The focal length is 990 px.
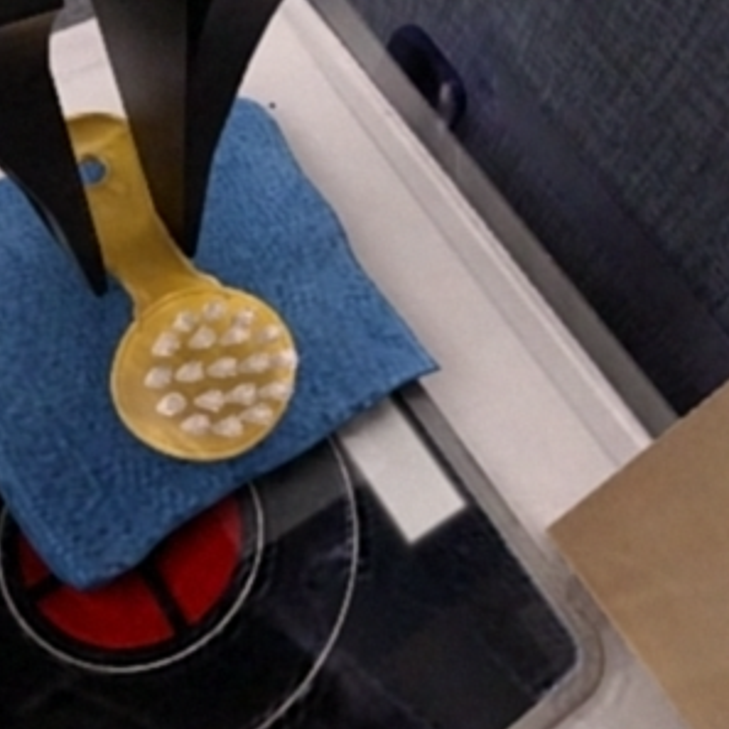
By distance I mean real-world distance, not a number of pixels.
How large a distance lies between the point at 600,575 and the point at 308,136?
152 mm

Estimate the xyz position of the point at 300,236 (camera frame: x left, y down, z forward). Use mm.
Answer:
(17, -35, 271)

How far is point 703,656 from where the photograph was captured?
0.222m

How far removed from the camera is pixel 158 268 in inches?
9.06

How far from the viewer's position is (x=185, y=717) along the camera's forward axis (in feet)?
0.745

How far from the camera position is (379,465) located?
25.6cm

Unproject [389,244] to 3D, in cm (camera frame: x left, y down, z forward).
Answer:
(-0.7, -3.5, 28.8)

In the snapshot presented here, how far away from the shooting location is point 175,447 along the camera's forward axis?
217mm

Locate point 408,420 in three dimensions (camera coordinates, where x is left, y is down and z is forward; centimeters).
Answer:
(-1.2, 1.5, 26.2)

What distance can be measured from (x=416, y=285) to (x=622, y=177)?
117 millimetres

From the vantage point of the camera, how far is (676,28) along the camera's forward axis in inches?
11.74

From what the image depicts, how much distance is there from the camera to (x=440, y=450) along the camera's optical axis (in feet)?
0.854

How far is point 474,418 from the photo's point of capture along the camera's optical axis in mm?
270

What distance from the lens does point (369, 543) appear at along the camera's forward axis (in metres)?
0.248

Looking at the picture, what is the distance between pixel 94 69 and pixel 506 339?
0.486ft

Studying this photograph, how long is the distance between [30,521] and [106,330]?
5.1cm

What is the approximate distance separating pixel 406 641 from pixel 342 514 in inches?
1.34
